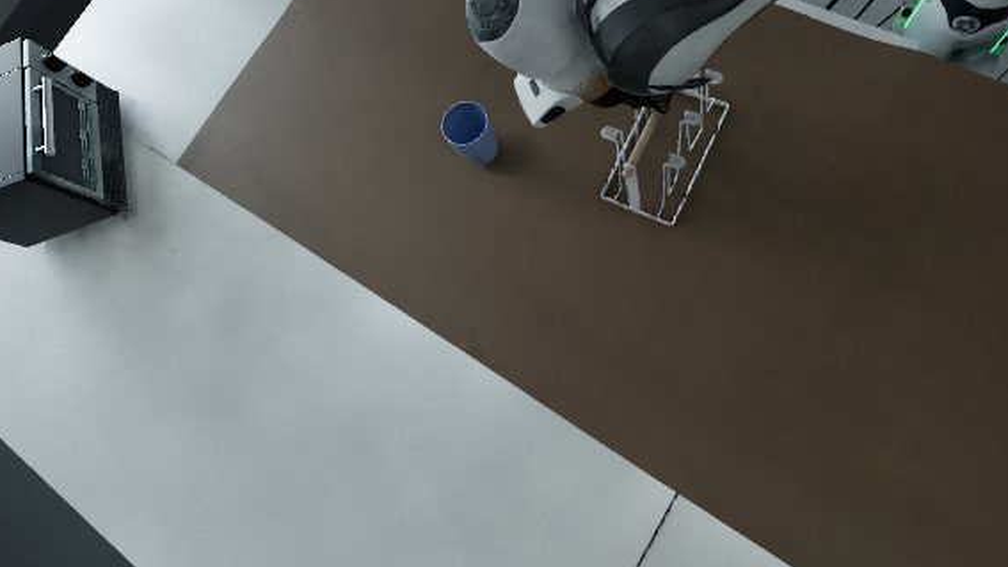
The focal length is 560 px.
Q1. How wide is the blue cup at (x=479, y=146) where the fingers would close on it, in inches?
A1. 4.2

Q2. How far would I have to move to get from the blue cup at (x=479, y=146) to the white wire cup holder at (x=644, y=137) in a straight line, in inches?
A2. 11.4

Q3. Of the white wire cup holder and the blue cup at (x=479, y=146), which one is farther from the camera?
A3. blue cup

